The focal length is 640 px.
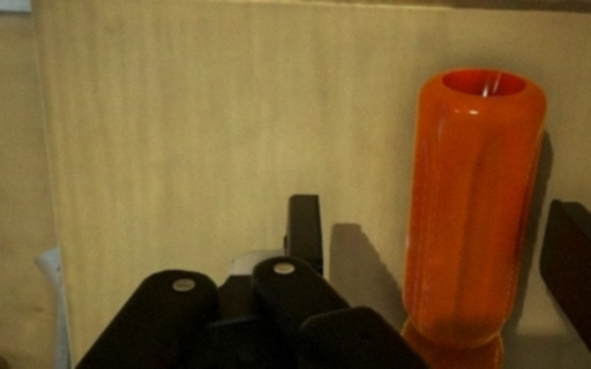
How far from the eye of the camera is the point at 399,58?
173 mm

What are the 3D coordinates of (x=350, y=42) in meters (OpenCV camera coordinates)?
(0.015, -0.038, 0.172)

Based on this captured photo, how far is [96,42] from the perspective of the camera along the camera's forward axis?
17.6cm

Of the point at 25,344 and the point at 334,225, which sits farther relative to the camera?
the point at 25,344

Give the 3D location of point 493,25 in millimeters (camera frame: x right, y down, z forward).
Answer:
(52, -42, 169)

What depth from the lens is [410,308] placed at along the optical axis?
17.6cm

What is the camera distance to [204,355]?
11.4 centimetres

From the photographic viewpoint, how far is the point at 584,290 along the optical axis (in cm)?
14.1

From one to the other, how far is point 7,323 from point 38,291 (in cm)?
2.1

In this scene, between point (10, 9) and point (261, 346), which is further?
point (10, 9)

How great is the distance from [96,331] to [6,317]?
0.214ft

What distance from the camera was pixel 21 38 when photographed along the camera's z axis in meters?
0.21

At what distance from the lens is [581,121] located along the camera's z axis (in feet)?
0.58

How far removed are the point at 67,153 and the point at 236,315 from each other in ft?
0.32

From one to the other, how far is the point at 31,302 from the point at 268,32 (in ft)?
0.49

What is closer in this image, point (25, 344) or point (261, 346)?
point (261, 346)

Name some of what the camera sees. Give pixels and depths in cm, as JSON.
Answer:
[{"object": "orange screwdriver", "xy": [462, 194], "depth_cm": 14.8}]

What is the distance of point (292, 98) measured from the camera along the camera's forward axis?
0.18 meters
